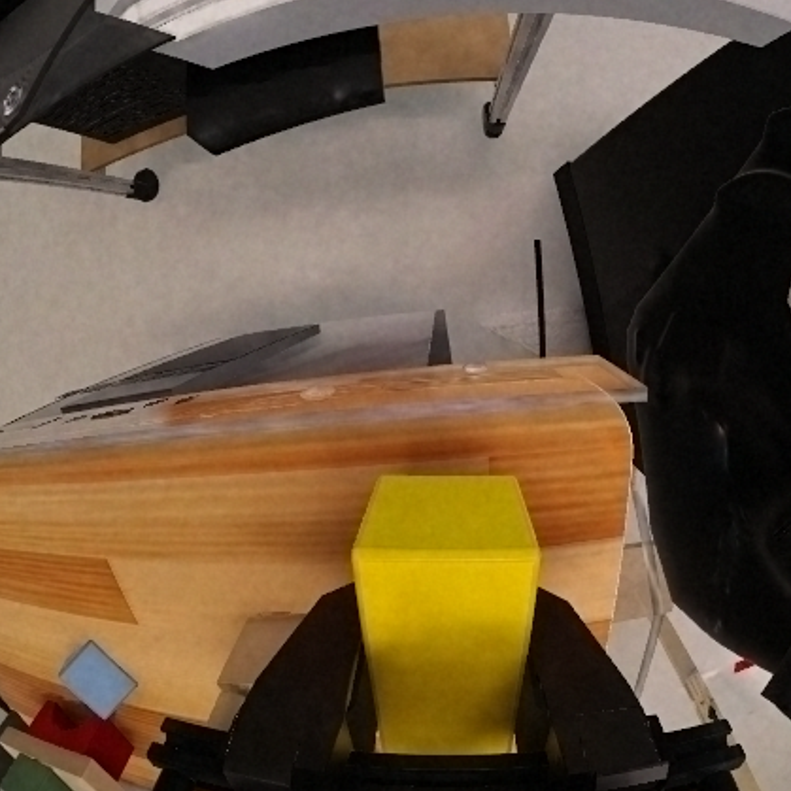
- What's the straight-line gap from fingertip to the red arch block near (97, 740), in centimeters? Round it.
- 22 cm
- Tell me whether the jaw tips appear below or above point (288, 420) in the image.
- below
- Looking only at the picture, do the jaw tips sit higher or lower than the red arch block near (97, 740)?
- higher
